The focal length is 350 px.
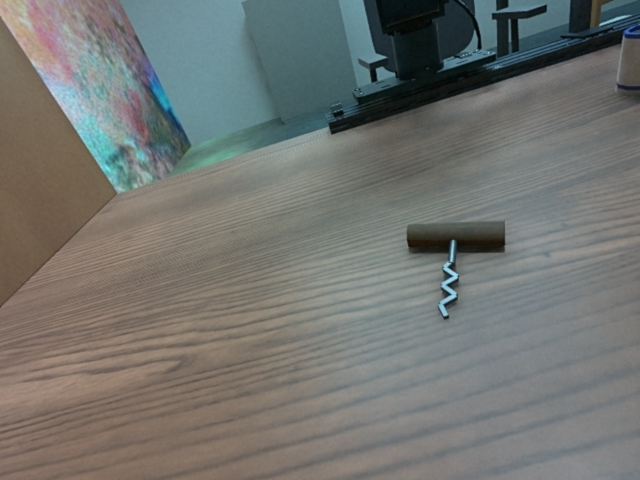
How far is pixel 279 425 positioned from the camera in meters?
0.168

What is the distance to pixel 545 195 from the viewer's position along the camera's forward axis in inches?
10.11

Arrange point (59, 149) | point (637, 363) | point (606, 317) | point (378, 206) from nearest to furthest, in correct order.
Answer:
point (637, 363)
point (606, 317)
point (378, 206)
point (59, 149)

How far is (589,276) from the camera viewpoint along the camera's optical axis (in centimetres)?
18.7

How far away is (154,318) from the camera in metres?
0.271

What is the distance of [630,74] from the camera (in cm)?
34.0

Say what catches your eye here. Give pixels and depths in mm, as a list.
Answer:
- corkscrew [449, 233]: 229 mm

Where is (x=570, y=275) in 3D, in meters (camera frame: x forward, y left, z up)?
(0.191, -0.136, -0.019)

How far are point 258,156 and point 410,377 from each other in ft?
1.491

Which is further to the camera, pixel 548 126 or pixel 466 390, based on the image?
pixel 548 126

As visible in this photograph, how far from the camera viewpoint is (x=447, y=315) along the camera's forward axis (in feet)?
0.619

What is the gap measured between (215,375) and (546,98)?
453 mm

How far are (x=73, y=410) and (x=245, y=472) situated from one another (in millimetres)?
133

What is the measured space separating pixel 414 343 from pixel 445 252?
3.06 inches

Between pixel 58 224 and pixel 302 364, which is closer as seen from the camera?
pixel 302 364

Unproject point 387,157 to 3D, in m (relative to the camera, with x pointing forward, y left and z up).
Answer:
(0.400, -0.077, 0.094)

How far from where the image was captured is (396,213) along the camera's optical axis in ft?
0.970

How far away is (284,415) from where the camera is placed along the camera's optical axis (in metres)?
0.172
